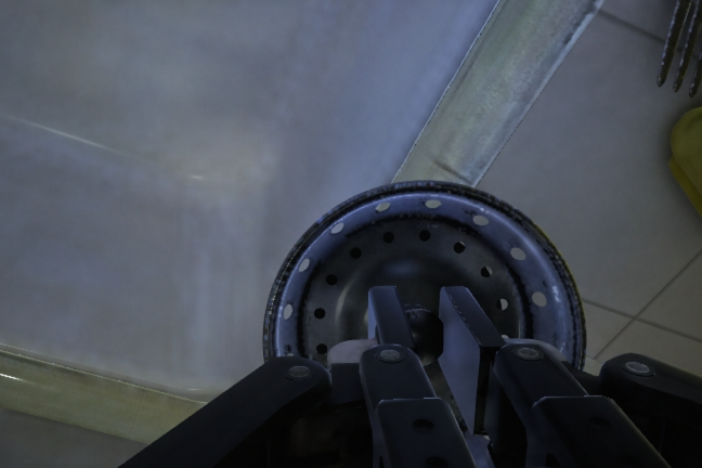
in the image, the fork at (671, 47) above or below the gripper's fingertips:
above
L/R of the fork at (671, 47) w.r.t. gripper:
right
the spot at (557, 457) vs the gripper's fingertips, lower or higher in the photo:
lower
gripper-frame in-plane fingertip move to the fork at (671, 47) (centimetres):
right by 8.4, then up by 7.1
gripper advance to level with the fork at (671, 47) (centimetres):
4.8
